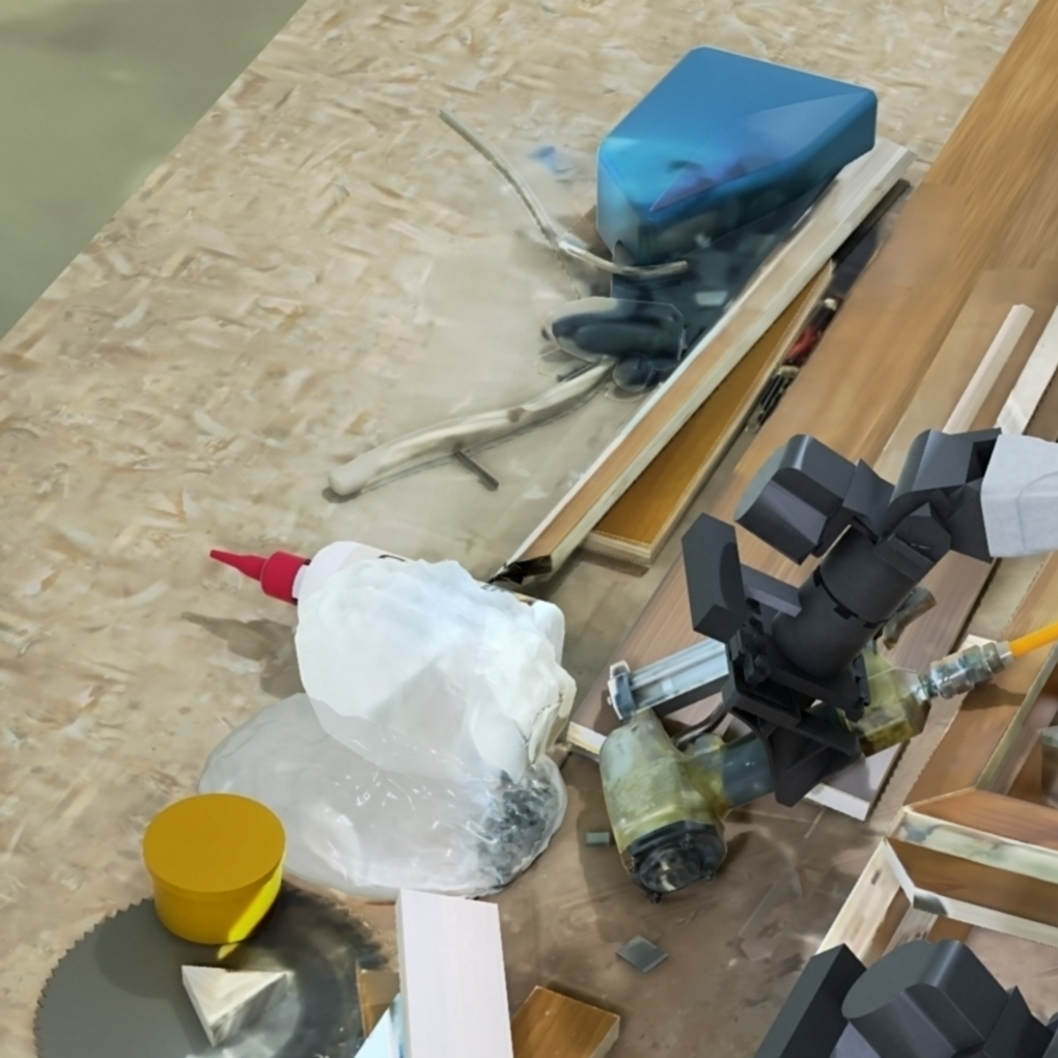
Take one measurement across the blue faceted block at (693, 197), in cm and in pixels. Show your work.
Actual span ≈ 16.1 cm
Opposite edges: (615, 126), (763, 261)
Span in the image = √((763 - 615)² + (261 - 126)²) = 200 px
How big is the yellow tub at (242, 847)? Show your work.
Actual span ≈ 10.1 cm
Opposite edges: (214, 793), (214, 943)
Span in the image = 943 - 793 = 150 px
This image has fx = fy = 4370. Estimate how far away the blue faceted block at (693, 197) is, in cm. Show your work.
Distance from the camera = focal length · actual span / span in the image = 4370 · 16.1 / 200 = 351.8 cm
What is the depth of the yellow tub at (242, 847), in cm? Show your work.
Distance from the camera = focal length · actual span / span in the image = 4370 · 10.1 / 150 = 294.2 cm
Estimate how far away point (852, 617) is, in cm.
277.0
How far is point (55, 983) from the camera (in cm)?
280.1
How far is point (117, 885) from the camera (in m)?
2.88
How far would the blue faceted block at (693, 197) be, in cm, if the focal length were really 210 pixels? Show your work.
Distance from the camera = focal length · actual span / span in the image = 210 · 16.1 / 200 = 16.9 cm
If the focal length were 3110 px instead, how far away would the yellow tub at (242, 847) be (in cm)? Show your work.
Distance from the camera = focal length · actual span / span in the image = 3110 · 10.1 / 150 = 209.4 cm
